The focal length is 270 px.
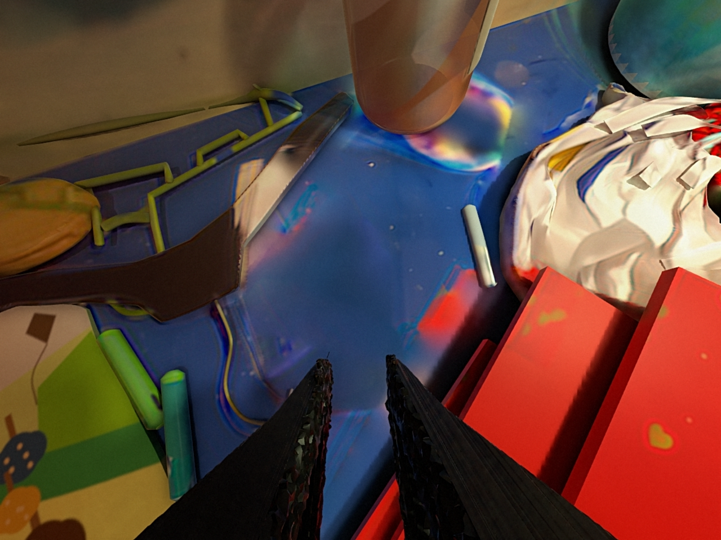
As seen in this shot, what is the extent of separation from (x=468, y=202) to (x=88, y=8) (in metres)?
0.28

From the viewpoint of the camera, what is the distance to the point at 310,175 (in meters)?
0.22

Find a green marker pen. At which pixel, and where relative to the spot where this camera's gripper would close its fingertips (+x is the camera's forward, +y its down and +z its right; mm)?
[142, 388], offset (82, 42, -145)

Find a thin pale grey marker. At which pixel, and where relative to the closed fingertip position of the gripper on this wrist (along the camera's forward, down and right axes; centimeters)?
(479, 239), offset (9.3, -5.9, 8.6)

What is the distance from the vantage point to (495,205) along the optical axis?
204mm

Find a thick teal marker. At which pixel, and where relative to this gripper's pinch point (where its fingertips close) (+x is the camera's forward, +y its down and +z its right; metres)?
(177, 463), offset (0.064, 0.080, -0.110)

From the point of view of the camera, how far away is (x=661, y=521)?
0.328ft

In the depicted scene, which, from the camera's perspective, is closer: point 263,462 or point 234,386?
point 263,462

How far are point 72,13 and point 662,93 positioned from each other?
15.72 inches

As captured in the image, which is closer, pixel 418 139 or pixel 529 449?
pixel 529 449

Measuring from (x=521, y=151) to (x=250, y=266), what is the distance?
0.23 metres

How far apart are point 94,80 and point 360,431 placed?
0.31 m

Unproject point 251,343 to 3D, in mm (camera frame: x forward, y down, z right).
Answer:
(191, 53, -78)

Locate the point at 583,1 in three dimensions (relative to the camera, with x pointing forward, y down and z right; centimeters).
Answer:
(24.4, -24.5, 20.4)

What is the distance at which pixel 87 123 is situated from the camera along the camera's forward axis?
0.22 metres

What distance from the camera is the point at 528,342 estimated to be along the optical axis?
0.453 ft

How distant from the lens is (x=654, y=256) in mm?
156

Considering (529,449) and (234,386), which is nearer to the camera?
(529,449)

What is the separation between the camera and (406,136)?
225 mm

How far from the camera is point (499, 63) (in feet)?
0.77
